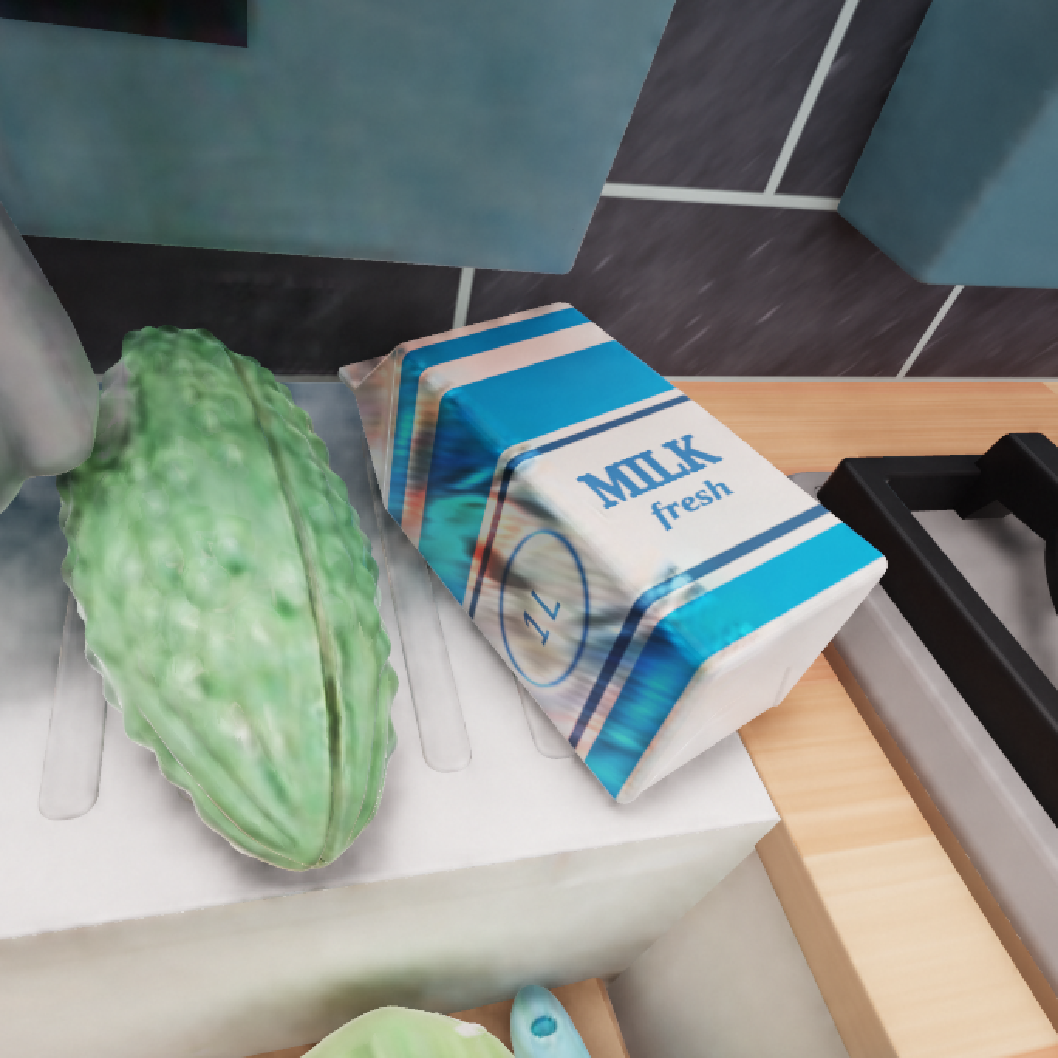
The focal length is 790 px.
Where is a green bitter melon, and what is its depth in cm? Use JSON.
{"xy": [232, 661], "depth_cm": 9.0}
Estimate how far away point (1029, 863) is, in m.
0.114
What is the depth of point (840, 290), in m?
0.197
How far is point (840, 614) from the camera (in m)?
0.112
